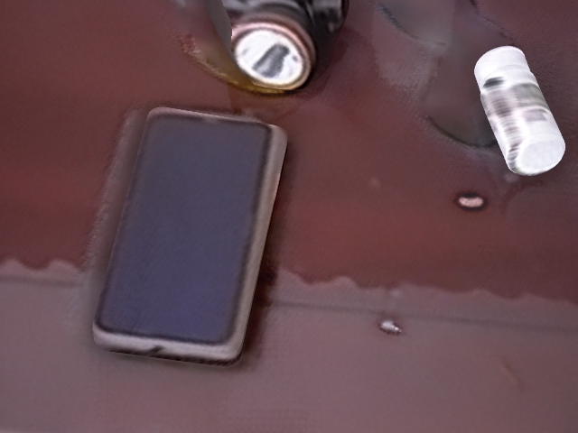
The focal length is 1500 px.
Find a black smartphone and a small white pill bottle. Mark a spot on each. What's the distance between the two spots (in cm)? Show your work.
Black smartphone: pixel (202, 299), depth ~ 70.3 cm
Small white pill bottle: pixel (523, 153), depth ~ 74.1 cm
Difference across the image ~ 17.1 cm
Depth difference = 74.1 - 70.3 = 3.8 cm
Distance = sqrt(difference across the image**2 + depth difference**2) = sqrt(17.1**2 + 3.8**2) = 17.5 cm
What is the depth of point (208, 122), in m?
0.773
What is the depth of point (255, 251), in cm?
72.1
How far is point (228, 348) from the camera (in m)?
0.685
